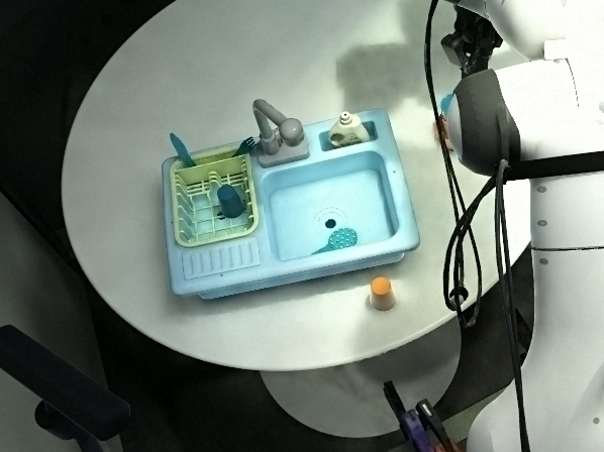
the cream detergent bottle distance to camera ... 1.26 m
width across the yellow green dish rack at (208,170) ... 0.14 m
